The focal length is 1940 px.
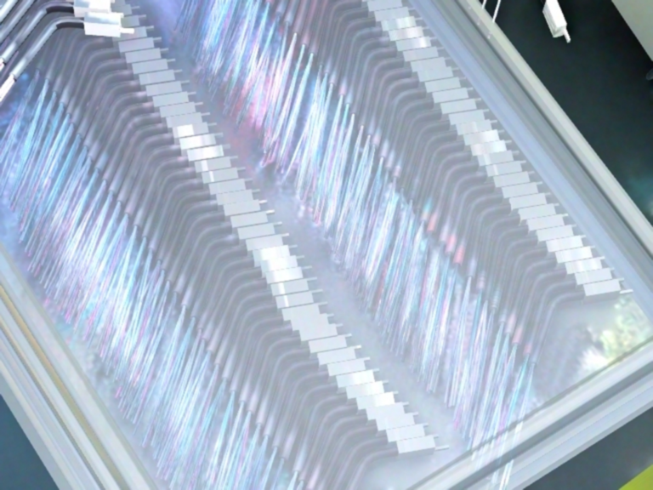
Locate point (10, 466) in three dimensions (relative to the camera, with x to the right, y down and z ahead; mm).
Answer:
(-156, 109, 957)

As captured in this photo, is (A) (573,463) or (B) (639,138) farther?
(B) (639,138)

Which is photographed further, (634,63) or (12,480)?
(634,63)

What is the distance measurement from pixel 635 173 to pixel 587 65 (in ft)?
0.226

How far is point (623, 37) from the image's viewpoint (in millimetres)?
1072

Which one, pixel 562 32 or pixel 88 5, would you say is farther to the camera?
pixel 562 32

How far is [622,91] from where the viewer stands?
1059mm

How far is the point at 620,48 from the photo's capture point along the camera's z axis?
106.9 centimetres

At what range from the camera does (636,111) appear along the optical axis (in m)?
1.054

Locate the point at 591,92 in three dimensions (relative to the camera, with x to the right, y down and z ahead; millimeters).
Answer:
(144, -83, 1058)

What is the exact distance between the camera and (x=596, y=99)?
3.465ft

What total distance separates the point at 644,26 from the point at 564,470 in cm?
22.4

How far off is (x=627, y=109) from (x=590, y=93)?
0.022 metres

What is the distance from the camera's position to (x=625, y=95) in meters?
1.058

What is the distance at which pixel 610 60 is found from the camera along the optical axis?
1066mm

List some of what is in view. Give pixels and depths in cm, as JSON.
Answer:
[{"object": "wire harness", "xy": [91, 27], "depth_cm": 99.2}]

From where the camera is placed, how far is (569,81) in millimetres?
1060

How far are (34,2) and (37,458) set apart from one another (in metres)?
0.234
